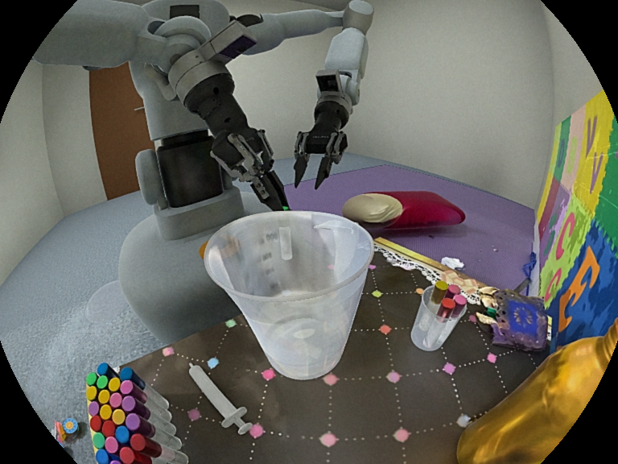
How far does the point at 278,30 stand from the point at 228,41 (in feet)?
1.354

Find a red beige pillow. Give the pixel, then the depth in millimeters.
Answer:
(394, 205), 967 millimeters

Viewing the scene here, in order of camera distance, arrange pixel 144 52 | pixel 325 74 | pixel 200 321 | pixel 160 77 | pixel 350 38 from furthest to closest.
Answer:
pixel 350 38 > pixel 200 321 > pixel 325 74 > pixel 160 77 > pixel 144 52

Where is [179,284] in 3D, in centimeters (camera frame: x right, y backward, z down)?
(-24.9, -37.9, 10.2)

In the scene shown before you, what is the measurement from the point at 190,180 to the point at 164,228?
129mm

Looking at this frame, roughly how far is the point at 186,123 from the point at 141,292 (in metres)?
0.371

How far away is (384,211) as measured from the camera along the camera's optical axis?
0.929 meters

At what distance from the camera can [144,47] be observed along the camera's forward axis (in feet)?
0.512

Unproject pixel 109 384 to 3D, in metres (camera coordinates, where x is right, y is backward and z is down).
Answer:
(-0.179, -0.111, 0.137)

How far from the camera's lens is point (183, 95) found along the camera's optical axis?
8.27 inches

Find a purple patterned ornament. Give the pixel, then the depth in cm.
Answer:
(525, 329), 19.0 cm

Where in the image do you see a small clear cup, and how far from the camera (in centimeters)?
(426,329), 21.6 centimeters

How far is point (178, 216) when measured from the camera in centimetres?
45.4

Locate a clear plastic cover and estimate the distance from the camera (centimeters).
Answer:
[99, 310], 55.4 centimeters

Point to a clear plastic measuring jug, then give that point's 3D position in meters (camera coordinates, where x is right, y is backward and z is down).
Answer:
(258, 262), at (-0.054, -0.238, 0.033)

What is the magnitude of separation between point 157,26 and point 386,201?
3.288 ft

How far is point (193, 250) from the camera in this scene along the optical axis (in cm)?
44.9

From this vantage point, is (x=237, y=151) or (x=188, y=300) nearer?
(x=237, y=151)

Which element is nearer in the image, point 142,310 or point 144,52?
point 144,52

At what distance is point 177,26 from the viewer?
0.163 m

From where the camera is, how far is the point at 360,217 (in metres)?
0.930

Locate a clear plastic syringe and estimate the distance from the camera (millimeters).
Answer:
(203,383), 186 millimeters

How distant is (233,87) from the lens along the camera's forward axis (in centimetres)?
24.0
